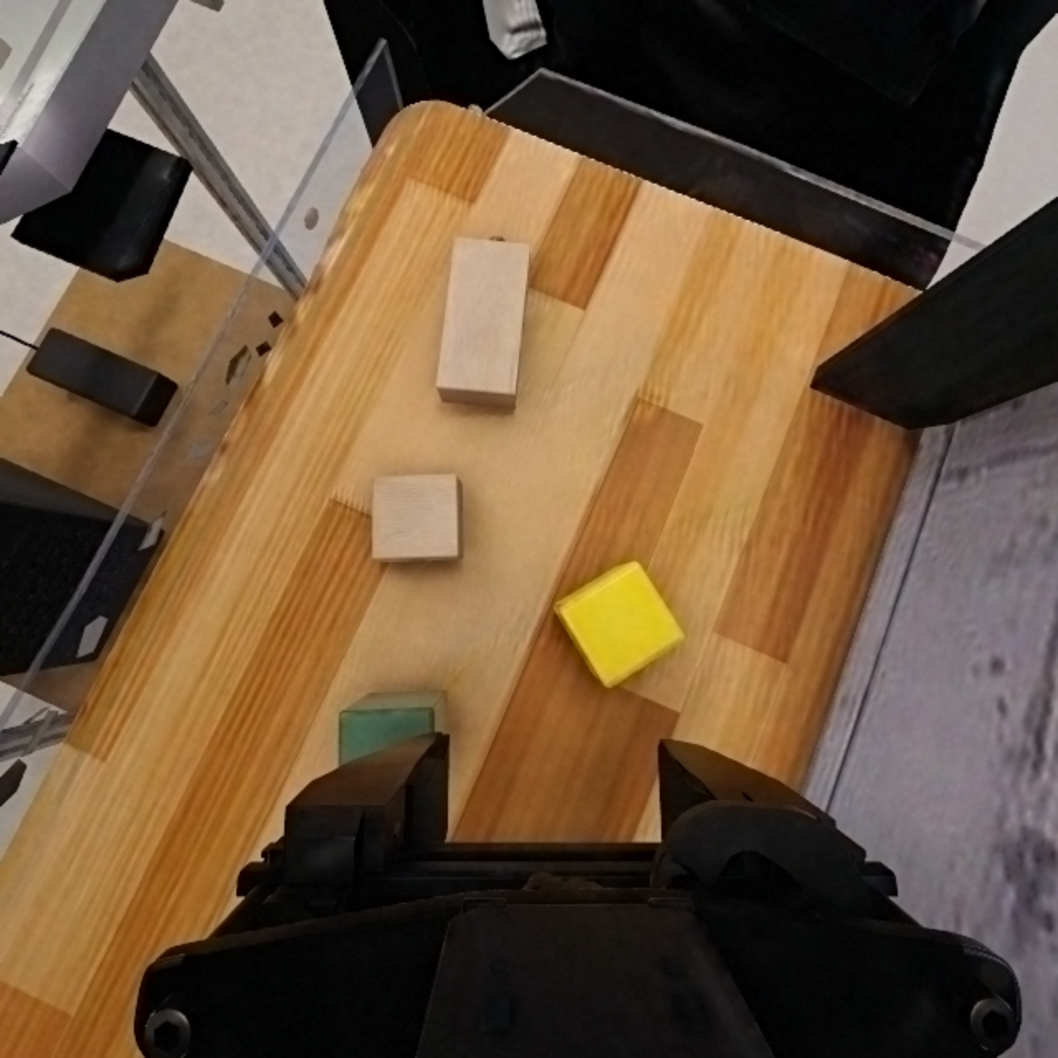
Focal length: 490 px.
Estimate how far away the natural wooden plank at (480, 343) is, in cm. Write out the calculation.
Physical span: about 6.2 cm
Opposite edges: (475, 404), (491, 241)
Apparent span = sqrt((491 - 475)^2 + (404 - 241)^2) = 164 px
Distance = focal length * physical span / apparent span = 490 * 6.2 / 164 = 18.5 cm
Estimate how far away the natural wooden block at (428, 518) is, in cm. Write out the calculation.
Physical span: about 3.1 cm
Opposite edges: (372, 518), (462, 518)
Apparent span = 462 - 372 = 90 px
Distance = focal length * physical span / apparent span = 490 * 3.1 / 90 = 16.9 cm
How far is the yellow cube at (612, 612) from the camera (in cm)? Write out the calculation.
Physical span: about 3.2 cm
Opposite edges: (592, 580), (646, 665)
Apparent span = sqrt((646 - 592)^2 + (665 - 580)^2) = 101 px
Distance = focal length * physical span / apparent span = 490 * 3.2 / 101 = 15.5 cm
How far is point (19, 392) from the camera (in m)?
0.580
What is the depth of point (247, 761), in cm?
17.5
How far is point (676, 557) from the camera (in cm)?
18.6
